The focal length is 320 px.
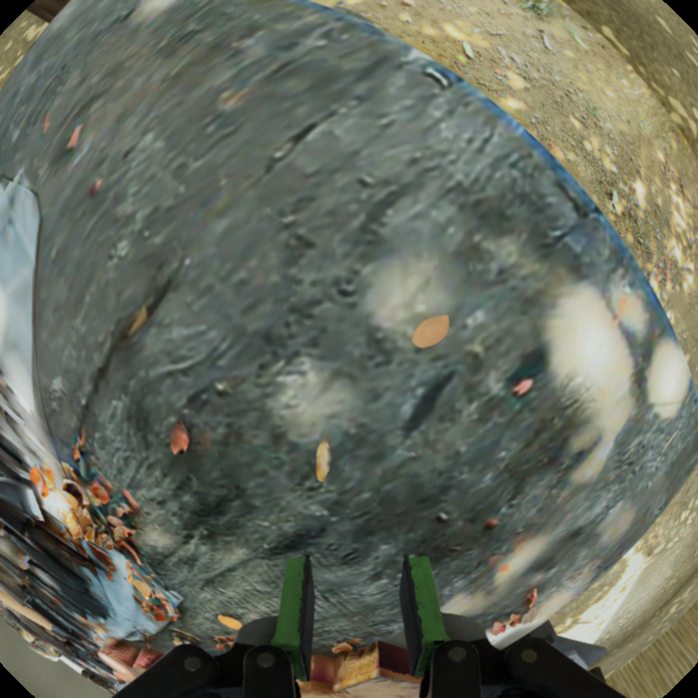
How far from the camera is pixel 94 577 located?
0.593ft

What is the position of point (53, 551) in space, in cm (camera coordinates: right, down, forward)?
(-29.7, 20.3, 18.0)

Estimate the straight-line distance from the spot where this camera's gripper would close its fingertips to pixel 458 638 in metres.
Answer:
0.046

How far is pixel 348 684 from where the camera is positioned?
15.5cm

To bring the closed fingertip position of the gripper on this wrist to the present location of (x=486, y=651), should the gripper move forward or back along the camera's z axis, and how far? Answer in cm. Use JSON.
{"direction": "back", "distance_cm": 4.4}

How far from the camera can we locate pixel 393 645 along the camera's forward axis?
18.4 cm

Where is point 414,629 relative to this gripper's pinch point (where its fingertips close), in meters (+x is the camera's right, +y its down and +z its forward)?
(0.015, -0.004, -0.032)

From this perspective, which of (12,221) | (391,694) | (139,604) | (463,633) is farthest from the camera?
(139,604)

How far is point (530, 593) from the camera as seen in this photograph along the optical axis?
6.67 inches

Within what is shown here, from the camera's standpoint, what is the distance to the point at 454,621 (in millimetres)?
66

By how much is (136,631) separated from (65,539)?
13.8 cm

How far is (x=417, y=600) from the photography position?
0.075 meters

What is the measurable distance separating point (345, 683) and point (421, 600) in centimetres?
20.8

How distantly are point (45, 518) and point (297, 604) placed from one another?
0.287 m

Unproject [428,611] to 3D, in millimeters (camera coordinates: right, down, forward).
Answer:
(23, 76, 70)

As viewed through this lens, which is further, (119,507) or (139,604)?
(139,604)

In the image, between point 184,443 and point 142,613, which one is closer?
point 184,443

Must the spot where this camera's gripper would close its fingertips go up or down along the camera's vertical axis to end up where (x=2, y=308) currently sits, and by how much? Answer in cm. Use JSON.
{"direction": "up", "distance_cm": 11.1}

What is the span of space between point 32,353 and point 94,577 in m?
0.218

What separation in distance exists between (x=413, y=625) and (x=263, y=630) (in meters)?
0.043

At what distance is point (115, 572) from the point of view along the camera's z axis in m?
0.175

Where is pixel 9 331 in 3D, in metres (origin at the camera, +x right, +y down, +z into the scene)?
(-0.242, -0.013, 0.139)

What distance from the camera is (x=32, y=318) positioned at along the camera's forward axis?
0.137m

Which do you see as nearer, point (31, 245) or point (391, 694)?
point (31, 245)

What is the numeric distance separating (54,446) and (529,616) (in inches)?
15.55

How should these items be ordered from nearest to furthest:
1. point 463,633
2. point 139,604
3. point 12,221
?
point 463,633 → point 12,221 → point 139,604

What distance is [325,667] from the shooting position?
0.178 meters
